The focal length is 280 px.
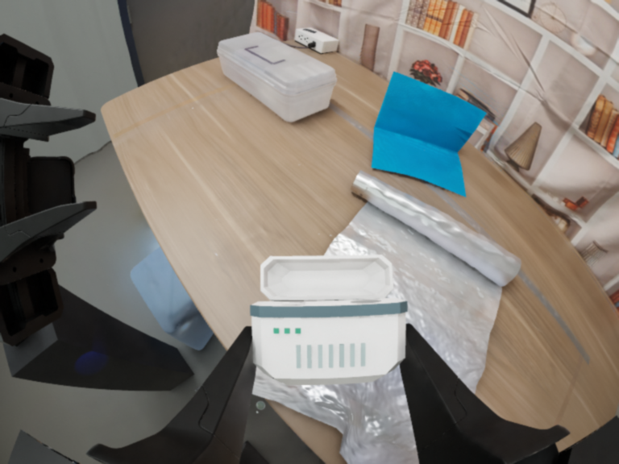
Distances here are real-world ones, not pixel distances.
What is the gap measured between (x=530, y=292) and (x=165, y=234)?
2.202 feet

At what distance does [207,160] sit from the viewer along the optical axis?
48.5 centimetres

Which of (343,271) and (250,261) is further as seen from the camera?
(250,261)

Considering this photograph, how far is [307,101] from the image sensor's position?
0.538 meters

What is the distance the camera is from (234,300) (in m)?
0.364

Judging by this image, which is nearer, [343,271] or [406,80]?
[343,271]

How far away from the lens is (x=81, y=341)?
1.160 ft

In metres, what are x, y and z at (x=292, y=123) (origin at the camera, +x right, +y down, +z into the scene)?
(-0.035, -0.230, 0.566)

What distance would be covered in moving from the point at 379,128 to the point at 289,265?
0.552 meters

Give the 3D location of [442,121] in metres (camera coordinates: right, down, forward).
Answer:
(0.289, -0.240, 0.531)

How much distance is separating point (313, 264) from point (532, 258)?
1.917 ft

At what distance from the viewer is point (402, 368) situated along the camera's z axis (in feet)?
0.336

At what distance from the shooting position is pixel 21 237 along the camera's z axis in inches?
3.37

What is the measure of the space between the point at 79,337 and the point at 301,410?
0.405 meters

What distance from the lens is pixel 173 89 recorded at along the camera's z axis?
60.2cm

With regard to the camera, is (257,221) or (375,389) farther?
(257,221)

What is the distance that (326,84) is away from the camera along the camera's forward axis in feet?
1.713
